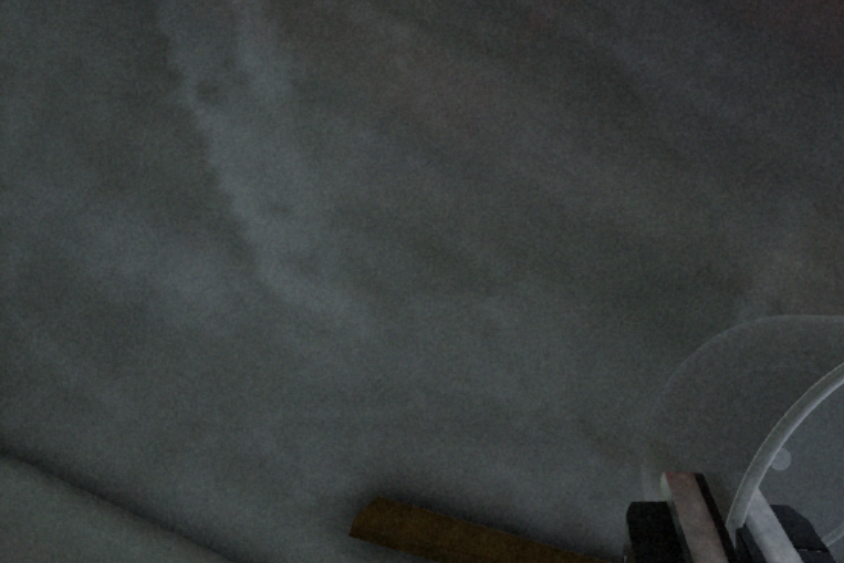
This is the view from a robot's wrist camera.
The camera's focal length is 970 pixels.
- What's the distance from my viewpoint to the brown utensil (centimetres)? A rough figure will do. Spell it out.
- Twenty-six centimetres.
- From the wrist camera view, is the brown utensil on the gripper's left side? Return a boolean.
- True
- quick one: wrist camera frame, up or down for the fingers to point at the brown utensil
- Down.
